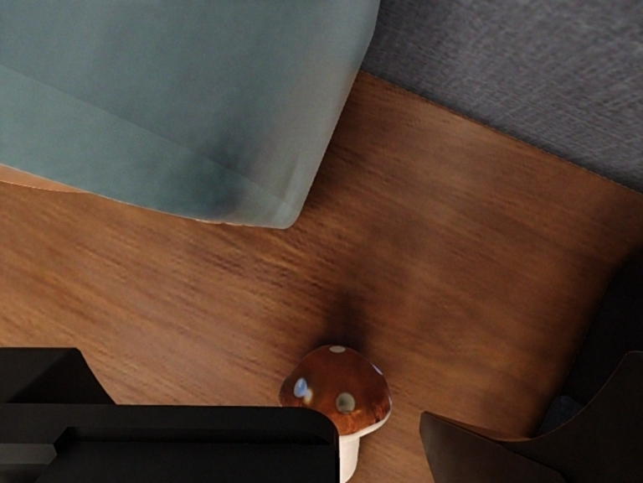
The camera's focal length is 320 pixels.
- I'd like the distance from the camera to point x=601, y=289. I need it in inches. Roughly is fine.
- roughly 7in
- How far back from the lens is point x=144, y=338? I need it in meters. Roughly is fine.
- roughly 0.19m
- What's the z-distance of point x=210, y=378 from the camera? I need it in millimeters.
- roughly 189mm
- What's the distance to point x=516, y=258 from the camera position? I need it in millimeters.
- roughly 181mm
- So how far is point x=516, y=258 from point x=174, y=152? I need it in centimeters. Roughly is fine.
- roughly 19cm
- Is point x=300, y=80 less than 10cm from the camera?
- yes
